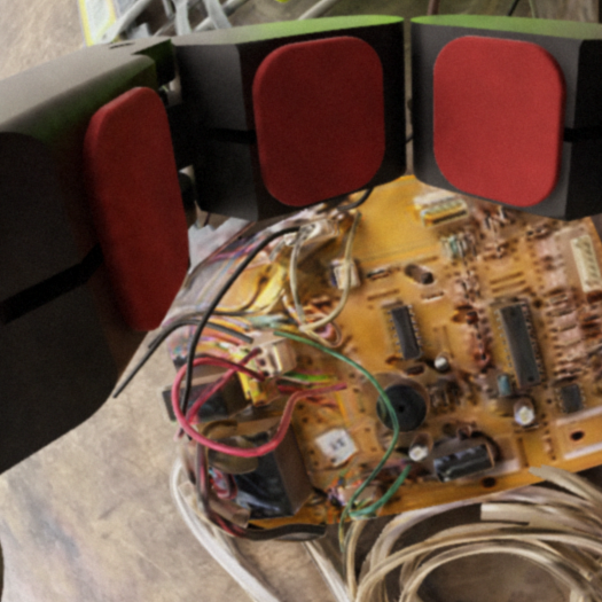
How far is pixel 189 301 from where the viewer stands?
0.213 m

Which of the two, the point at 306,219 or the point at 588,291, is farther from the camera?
the point at 306,219

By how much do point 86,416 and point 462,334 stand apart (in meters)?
0.133

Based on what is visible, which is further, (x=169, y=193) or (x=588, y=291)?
(x=588, y=291)

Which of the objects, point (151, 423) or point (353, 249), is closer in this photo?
point (353, 249)

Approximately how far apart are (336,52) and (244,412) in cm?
14.1

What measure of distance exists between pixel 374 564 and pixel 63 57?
0.190 meters

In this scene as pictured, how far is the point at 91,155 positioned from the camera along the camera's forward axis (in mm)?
67

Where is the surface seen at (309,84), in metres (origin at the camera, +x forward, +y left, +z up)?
(0.106, -0.001, 0.043)

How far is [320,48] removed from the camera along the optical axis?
10.3 centimetres

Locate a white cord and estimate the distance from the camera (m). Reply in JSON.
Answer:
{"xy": [249, 579], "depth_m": 0.247}

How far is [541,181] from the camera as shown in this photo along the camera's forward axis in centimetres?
10.1

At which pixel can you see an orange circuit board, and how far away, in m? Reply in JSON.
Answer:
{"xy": [345, 380], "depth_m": 0.194}

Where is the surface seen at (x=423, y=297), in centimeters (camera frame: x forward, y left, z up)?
(18.1, -4.0, 0.1)

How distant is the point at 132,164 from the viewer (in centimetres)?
7.6

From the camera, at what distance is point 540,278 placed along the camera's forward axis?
0.169 meters

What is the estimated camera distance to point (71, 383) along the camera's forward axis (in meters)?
0.073

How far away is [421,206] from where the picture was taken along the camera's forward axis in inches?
7.09

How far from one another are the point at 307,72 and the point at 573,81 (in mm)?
52
